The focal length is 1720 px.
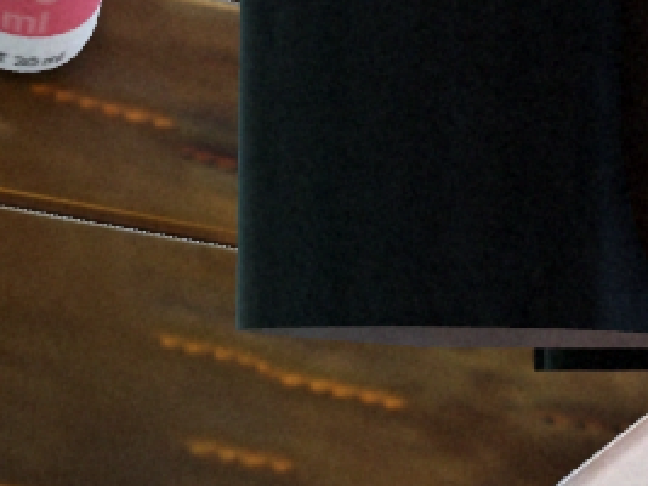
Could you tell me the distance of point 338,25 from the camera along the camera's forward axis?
0.046 m

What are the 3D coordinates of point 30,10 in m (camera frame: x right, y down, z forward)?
(-0.046, -0.036, 0.266)

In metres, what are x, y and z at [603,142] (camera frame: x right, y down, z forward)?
(0.008, -0.003, 0.047)

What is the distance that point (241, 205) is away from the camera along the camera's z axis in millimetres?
49

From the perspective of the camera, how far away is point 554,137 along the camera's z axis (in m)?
0.045

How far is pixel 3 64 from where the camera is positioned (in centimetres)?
27.7

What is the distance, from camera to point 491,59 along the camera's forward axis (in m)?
0.045

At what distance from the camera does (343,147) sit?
0.148 ft

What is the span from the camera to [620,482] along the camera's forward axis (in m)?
0.246

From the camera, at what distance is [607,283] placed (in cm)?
4.7

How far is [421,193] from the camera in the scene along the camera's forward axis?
1.75 inches

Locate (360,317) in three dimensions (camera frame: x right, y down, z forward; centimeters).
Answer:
(0.1, 0.2, 4.5)
